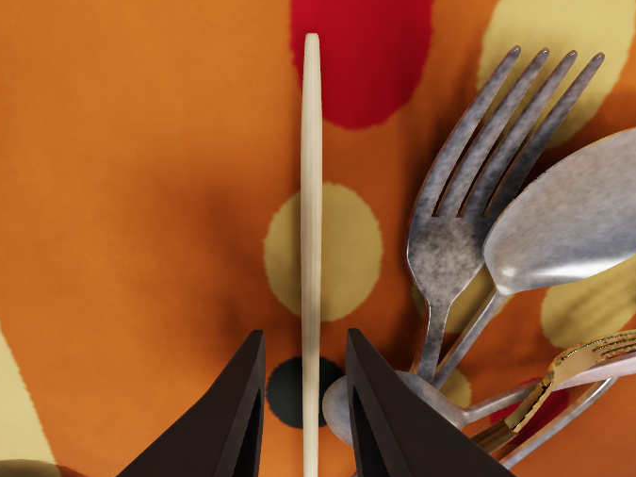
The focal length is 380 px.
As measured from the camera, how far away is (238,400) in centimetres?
7.0

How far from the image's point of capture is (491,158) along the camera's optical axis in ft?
0.284

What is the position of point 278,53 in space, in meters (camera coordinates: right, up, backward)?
(-0.008, 0.039, -0.080)

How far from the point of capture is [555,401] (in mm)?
141

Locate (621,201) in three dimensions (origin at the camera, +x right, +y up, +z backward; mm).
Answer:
(71, 9, -90)

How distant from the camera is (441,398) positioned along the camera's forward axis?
0.116 metres

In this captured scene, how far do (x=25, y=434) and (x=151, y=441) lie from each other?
0.042 meters

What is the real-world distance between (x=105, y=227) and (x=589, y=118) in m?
0.121

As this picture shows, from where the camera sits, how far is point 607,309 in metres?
0.121

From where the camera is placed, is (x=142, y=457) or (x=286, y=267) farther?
(x=286, y=267)

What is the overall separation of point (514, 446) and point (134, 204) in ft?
0.541

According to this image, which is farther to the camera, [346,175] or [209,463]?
[346,175]

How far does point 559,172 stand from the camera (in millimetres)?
83

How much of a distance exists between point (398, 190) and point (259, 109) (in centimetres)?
3.9

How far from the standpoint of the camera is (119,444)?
0.138 m

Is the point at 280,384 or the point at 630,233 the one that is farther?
the point at 280,384

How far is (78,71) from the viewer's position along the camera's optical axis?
3.09 inches
